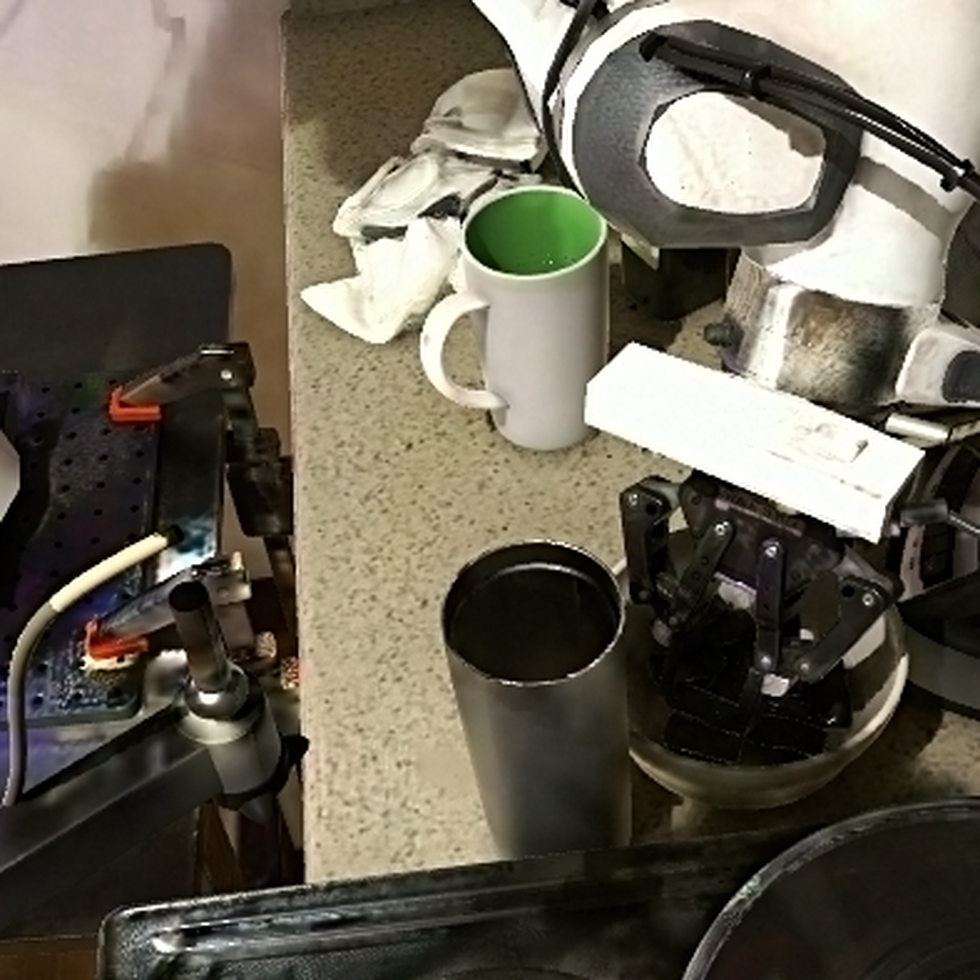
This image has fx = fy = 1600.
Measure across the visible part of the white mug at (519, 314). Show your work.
Real size: about 15.8 cm
Edge pixels: (500, 432), (540, 184)
Size in pixels = sqrt((540 - 500)^2 + (432 - 184)^2) = 251 px
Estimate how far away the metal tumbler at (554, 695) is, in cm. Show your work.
Real size: about 7.5 cm
Edge pixels: (458, 707), (626, 687)
Size in pixels = sqrt((626 - 458)^2 + (707 - 687)^2) = 169 px
Distance from the camera = focal length * real size / size in pixels = 1600 * 7.5 / 169 = 71.0 cm
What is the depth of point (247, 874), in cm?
169.4
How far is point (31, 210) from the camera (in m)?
1.537
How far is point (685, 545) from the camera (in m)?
0.855
